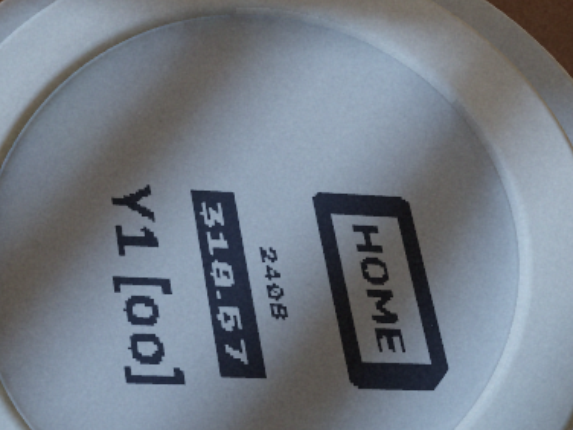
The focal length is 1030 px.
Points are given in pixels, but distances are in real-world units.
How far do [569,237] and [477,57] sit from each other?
21 millimetres

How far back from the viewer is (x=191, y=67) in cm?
10.9

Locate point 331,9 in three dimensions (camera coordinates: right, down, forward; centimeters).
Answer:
(0.5, -2.2, 11.0)

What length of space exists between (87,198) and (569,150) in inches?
1.92

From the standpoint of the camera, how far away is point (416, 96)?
0.108m

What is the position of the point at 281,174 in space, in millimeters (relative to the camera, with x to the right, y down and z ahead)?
(-1, -4, 105)

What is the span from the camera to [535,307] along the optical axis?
0.323 feet

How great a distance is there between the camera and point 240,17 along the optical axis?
111mm

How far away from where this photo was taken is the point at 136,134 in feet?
0.347

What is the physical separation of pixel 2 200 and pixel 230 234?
0.076ft

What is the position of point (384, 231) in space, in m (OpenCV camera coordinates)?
(0.010, 0.002, 0.103)

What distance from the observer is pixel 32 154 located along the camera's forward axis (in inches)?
4.10

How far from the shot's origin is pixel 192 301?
0.325 feet

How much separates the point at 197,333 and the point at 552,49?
0.553 feet

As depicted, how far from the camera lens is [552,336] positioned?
97 millimetres

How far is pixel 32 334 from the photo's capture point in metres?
0.097
